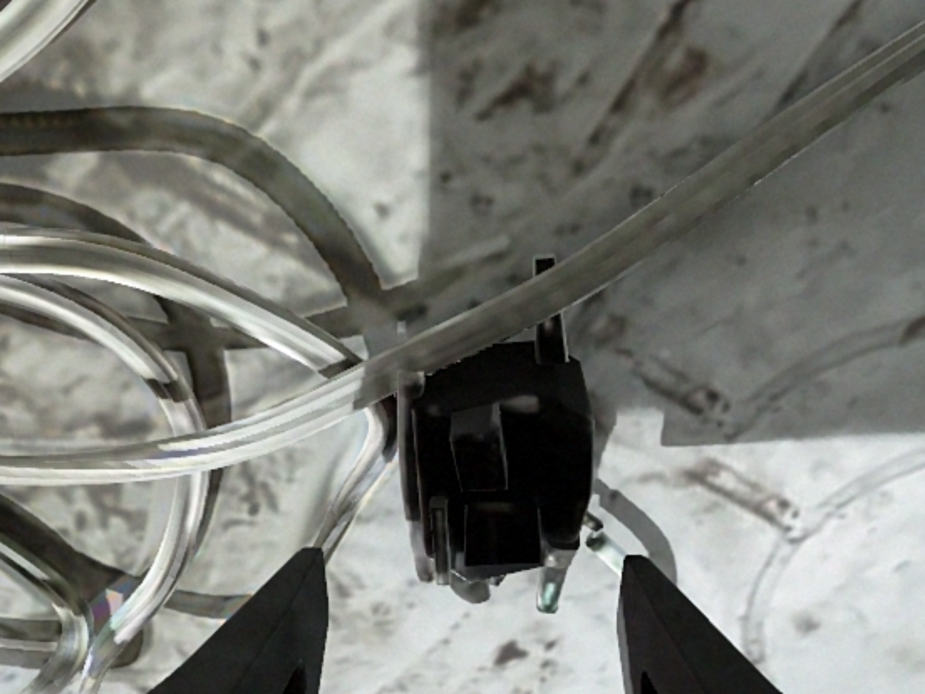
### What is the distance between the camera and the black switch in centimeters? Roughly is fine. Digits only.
10

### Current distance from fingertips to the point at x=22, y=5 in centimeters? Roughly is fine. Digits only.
10

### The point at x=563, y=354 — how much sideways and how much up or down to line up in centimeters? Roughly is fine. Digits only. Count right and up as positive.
(+1, +3)

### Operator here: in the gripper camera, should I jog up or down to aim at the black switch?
up

